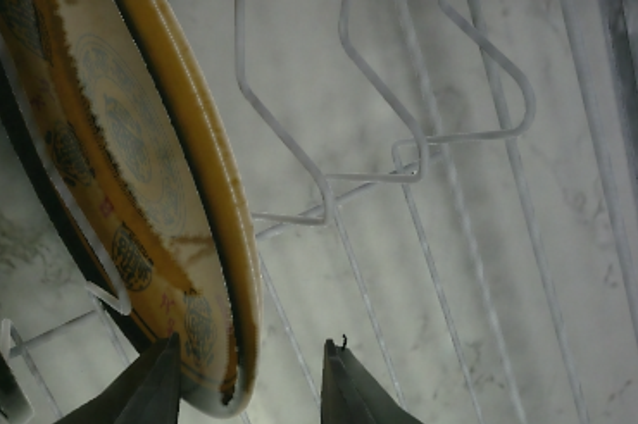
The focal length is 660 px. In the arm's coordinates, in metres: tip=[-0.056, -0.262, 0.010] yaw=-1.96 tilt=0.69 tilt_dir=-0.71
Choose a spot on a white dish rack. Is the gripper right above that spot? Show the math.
White dish rack: at (492, 69)
Going straight down, the gripper lands at: (223, 301)
Error right in the image ≈ 0.092 m
Error up in the image ≈ 0.060 m
Image right, in the arm's axes = (cos(yaw), sin(yaw)) = (cos(-1.96), sin(-1.96)) = (-0.379, -0.925)
Image up, in the arm's axes = (-sin(yaw), cos(yaw)) = (0.925, -0.379)
Move = error right * image right + error up * image up = 0.092 * (-0.379, -0.925) + 0.060 * (0.925, -0.379) = (0.021, -0.108) m
Goal = tip + move = (-0.056, -0.262) + (0.021, -0.108) = (-0.035, -0.370) m
Length of the move = sqrt(0.021^2 + (-0.108)^2) = 0.110 m
Lined up (within 0.02 m)? 0.110 >= 0.02, so no
